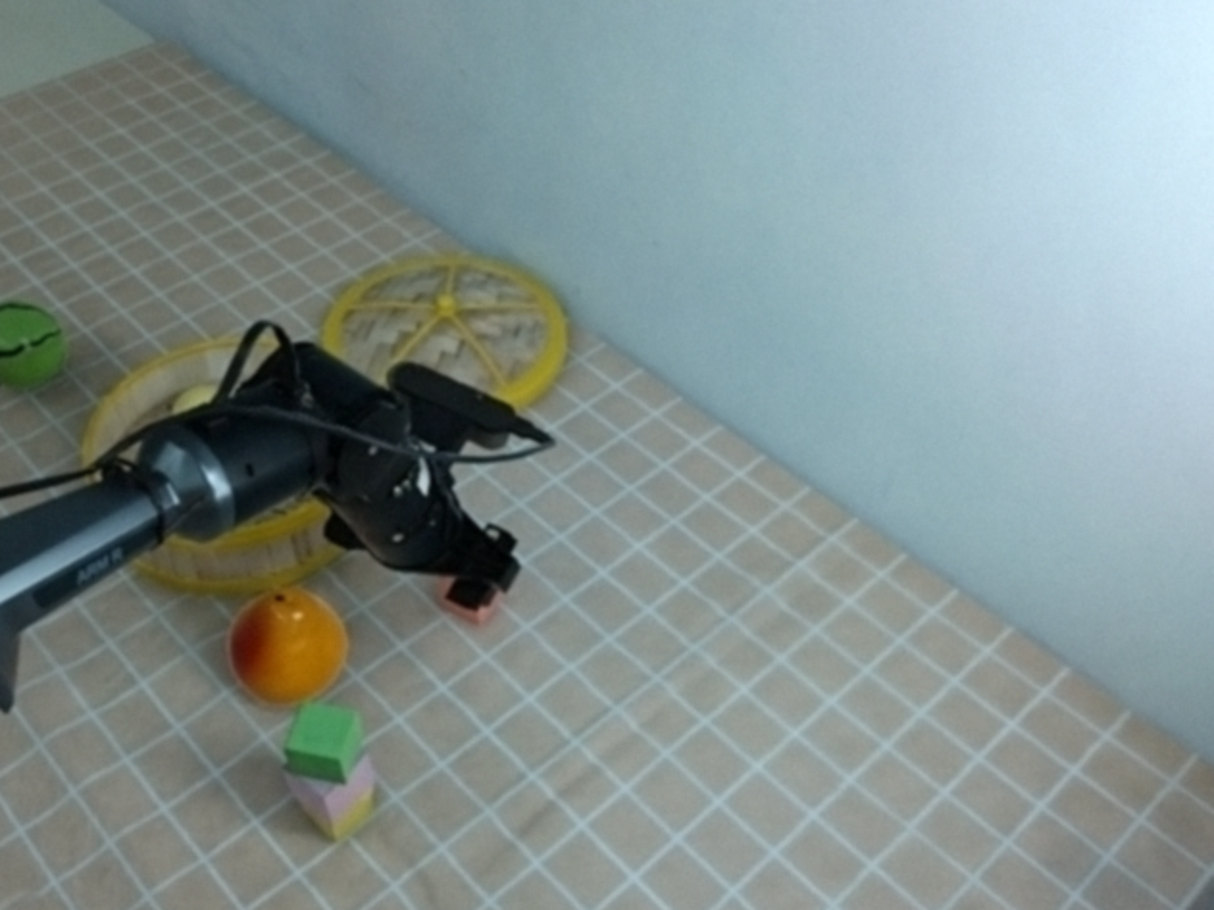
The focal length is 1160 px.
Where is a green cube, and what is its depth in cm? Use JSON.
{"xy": [331, 755], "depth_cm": 66.9}
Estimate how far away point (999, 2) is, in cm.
62.5
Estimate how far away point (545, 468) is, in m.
0.96
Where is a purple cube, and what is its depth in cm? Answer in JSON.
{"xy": [328, 808], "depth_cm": 69.7}
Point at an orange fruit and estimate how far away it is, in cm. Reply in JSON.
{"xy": [283, 658], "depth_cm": 76.5}
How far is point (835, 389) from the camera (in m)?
0.87
